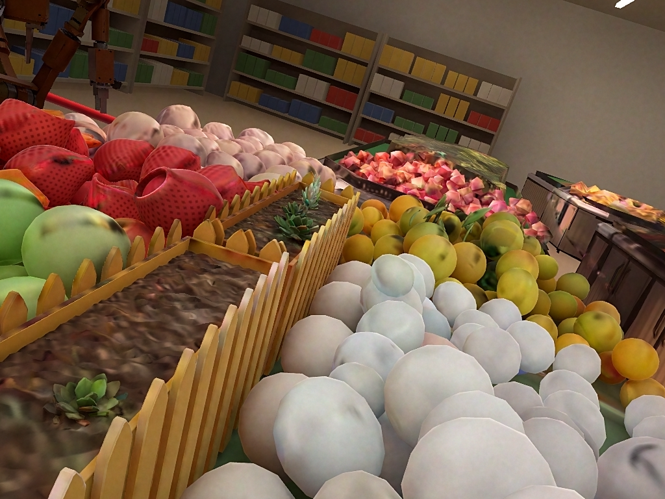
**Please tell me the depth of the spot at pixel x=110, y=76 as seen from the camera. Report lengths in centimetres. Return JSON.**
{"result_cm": 145.8}

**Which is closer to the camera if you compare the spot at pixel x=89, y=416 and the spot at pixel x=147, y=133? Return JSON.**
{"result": "spot at pixel x=89, y=416"}

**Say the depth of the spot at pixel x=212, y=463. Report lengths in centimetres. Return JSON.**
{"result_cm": 45.9}

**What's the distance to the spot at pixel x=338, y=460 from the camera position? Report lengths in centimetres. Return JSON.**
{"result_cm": 35.6}

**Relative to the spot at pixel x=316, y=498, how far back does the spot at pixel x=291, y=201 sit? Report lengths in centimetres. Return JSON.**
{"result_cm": 51.5}

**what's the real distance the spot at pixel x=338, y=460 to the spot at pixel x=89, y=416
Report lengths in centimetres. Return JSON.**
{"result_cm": 15.2}

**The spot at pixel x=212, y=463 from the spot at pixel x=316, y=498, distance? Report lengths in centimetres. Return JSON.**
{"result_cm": 15.6}

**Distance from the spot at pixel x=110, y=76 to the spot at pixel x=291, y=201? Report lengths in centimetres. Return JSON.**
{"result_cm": 88.2}

